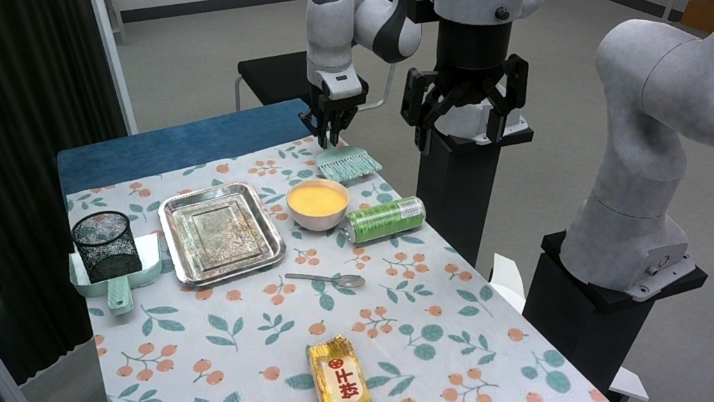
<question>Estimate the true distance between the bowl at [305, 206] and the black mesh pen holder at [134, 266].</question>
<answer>310 millimeters.</answer>
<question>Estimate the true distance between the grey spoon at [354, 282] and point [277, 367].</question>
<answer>199 millimeters.</answer>
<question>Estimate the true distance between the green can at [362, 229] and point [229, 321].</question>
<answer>271 millimeters.</answer>
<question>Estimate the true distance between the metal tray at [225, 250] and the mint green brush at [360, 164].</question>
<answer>340 millimeters.</answer>
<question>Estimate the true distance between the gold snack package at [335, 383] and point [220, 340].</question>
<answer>206 millimeters.</answer>
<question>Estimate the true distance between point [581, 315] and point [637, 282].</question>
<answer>101 millimeters.</answer>
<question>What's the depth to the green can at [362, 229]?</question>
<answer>922 millimeters.</answer>
